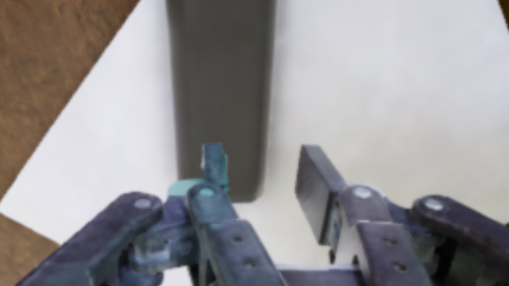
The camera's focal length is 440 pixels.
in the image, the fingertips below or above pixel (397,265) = above
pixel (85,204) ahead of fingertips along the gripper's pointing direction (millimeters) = 95
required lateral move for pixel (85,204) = left
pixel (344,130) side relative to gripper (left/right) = right
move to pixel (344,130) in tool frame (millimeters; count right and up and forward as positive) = 66, -20, 90
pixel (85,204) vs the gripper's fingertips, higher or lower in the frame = lower
